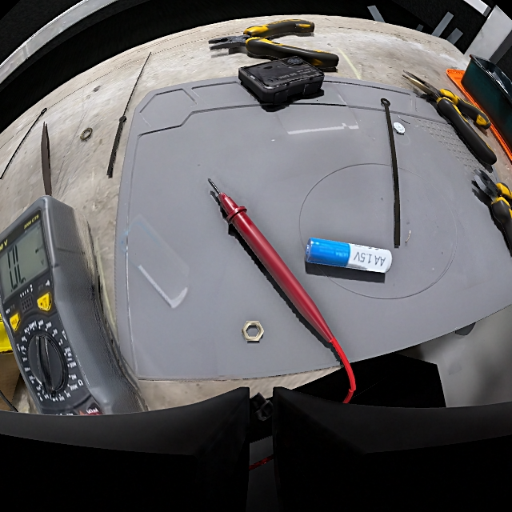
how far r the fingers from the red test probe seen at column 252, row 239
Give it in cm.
8.4cm

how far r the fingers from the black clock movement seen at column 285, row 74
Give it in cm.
20.7cm

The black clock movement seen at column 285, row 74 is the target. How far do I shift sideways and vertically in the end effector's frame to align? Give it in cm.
2.1cm right / 19.1cm up

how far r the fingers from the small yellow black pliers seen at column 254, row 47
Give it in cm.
26.2cm

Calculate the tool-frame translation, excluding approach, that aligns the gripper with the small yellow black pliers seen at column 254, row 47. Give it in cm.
0.3cm left / 24.7cm up

